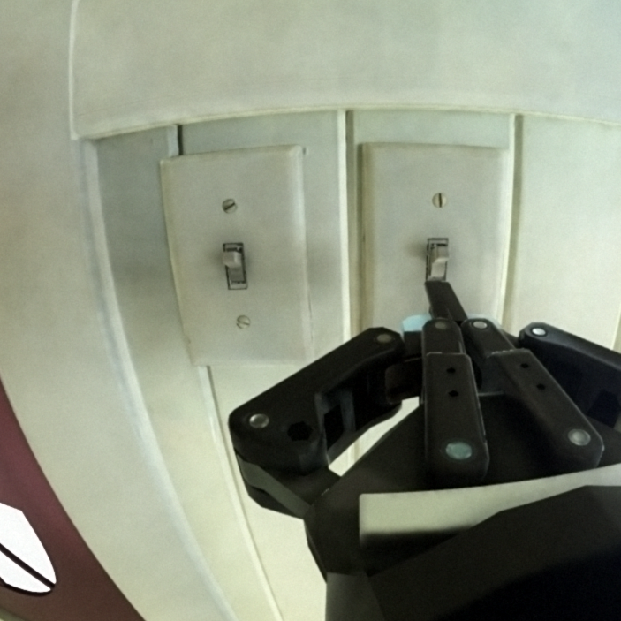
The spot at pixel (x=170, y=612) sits 0.34m from the camera.
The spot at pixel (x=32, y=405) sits 0.24m from the camera.
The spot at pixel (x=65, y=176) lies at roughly 0.18m from the camera.
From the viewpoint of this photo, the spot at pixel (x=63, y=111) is 0.17m away.
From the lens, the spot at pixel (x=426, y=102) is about 0.15m away.
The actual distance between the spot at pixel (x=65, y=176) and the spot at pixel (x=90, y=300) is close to 0.07m.
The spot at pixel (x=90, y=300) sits 0.20m from the camera.
